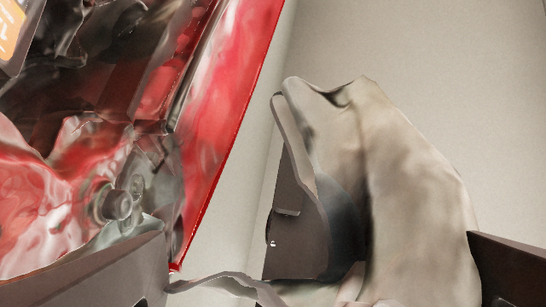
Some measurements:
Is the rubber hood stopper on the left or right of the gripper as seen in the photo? left
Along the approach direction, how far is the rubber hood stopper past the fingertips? 17.1 cm
